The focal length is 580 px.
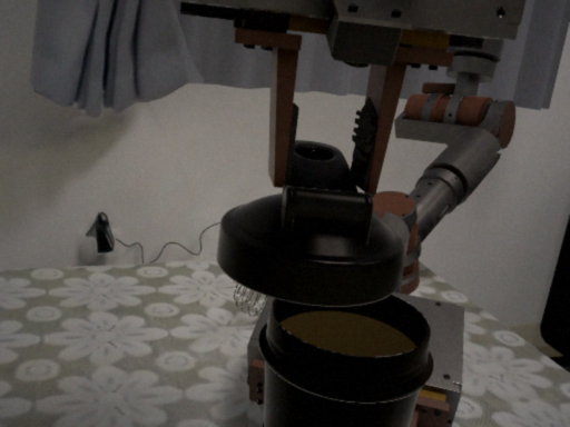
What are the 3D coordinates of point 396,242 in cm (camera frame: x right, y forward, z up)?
(5.3, 27.4, -1.4)

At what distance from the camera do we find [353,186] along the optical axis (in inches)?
10.68

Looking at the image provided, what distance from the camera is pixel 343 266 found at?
0.799 feet

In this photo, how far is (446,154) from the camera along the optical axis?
67.8 centimetres

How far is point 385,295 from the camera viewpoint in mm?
262

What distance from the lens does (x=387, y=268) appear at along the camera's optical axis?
257mm

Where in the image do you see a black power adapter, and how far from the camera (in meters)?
[101,231], 1.192 meters

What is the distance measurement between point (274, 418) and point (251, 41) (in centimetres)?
18.1

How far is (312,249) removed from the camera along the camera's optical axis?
0.25 meters

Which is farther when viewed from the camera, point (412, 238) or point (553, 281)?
point (553, 281)

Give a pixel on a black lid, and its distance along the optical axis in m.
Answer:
[303, 241], 0.249 m

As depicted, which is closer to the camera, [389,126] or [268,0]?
[268,0]

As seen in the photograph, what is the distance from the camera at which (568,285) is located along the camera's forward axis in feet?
5.10

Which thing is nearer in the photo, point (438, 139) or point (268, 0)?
point (268, 0)

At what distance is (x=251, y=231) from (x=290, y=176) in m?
0.03

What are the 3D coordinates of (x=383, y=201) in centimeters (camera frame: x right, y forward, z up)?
(9.7, 57.4, 1.2)

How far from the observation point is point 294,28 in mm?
238

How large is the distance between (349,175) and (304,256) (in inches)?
2.18
